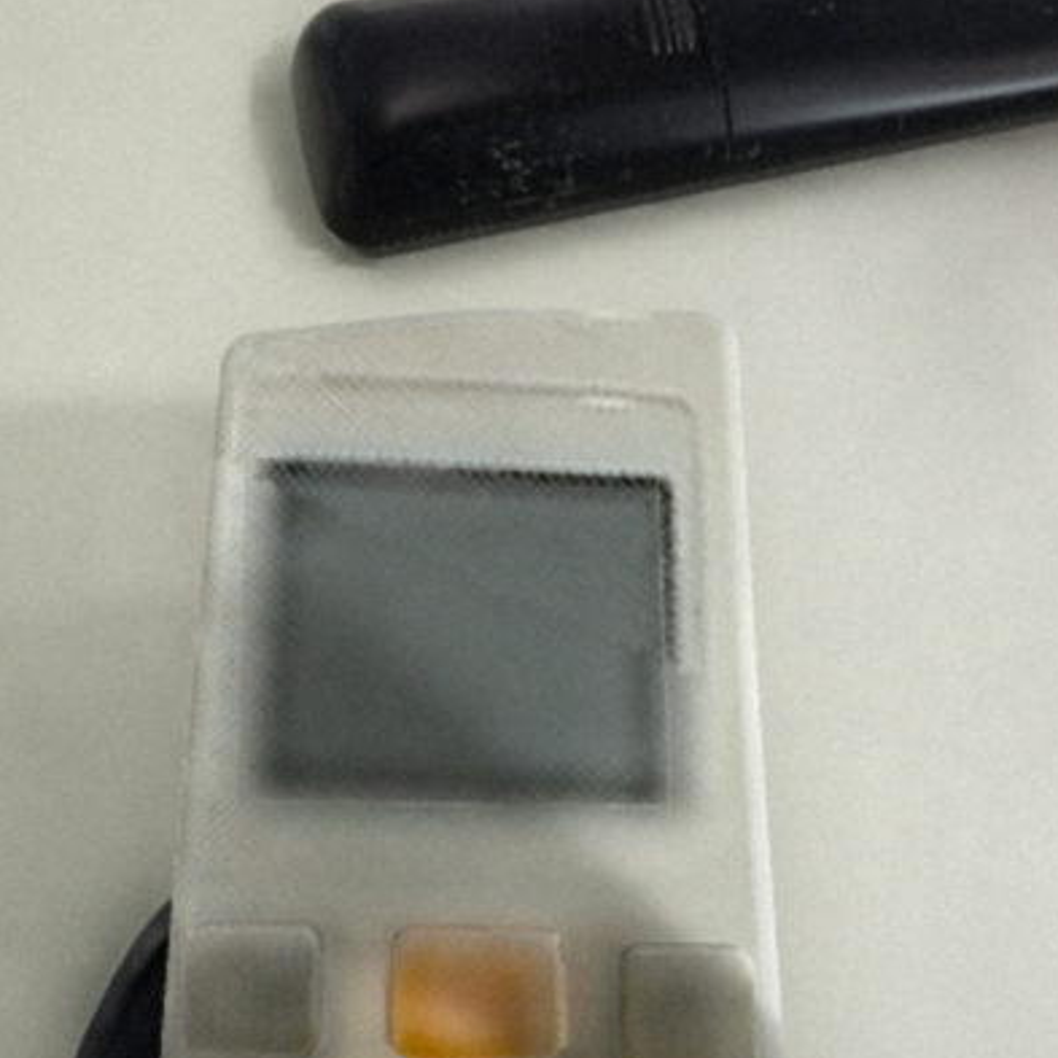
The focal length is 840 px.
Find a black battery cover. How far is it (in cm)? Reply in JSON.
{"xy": [496, 135], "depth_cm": 11.9}
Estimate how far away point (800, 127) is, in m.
0.125
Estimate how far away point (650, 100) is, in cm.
12.1
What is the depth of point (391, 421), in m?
0.063
